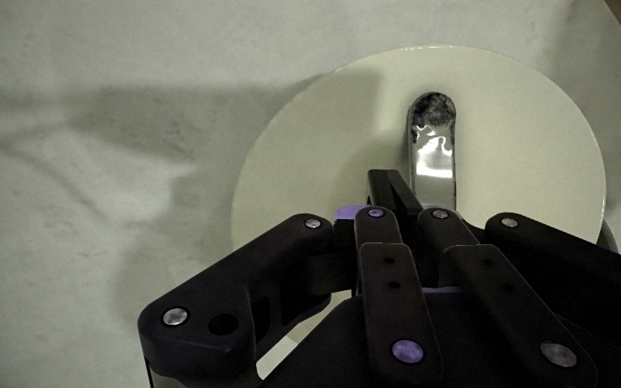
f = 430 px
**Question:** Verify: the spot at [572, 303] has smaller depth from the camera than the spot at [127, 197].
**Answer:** yes

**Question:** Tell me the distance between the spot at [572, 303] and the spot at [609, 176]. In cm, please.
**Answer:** approximately 30.4 centimetres

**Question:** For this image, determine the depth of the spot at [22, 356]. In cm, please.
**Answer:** approximately 43.1 centimetres

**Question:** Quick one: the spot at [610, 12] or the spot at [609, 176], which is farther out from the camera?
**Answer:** the spot at [609, 176]

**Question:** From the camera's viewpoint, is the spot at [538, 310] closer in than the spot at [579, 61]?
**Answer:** yes

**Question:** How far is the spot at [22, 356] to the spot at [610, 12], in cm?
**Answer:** approximately 58.9 centimetres

